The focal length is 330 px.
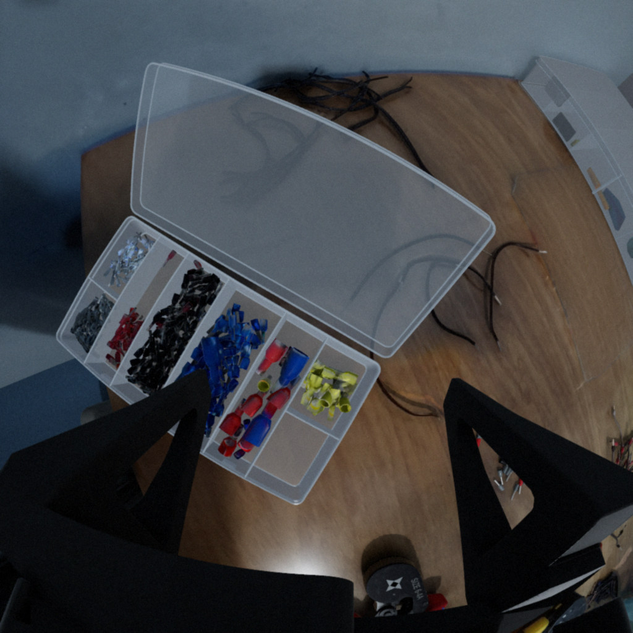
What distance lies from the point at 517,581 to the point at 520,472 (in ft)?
0.097

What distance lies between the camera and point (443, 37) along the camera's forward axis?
23.0 cm

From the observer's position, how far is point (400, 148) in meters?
0.254

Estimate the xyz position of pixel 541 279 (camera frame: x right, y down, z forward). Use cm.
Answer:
(20.3, -3.4, 24.6)

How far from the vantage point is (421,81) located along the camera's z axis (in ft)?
0.901

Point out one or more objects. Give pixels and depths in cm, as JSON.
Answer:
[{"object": "black ferrules", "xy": [156, 368], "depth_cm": 19.2}, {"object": "clear ferrule box", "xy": [271, 221], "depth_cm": 17.5}]

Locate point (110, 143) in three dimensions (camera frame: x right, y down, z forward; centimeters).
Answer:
(-19.2, -16.1, 23.3)

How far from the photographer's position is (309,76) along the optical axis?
0.258m

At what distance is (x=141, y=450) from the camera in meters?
0.069

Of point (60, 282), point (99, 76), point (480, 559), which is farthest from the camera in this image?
point (60, 282)

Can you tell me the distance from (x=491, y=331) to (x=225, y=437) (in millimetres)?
207

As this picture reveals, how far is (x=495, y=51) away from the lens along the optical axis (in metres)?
0.252

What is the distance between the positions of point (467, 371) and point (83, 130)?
38.4 cm

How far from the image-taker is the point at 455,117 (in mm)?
269

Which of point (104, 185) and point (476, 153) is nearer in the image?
point (104, 185)

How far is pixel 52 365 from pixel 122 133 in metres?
1.004

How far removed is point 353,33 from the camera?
21.3 cm

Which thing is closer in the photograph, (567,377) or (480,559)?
(480,559)
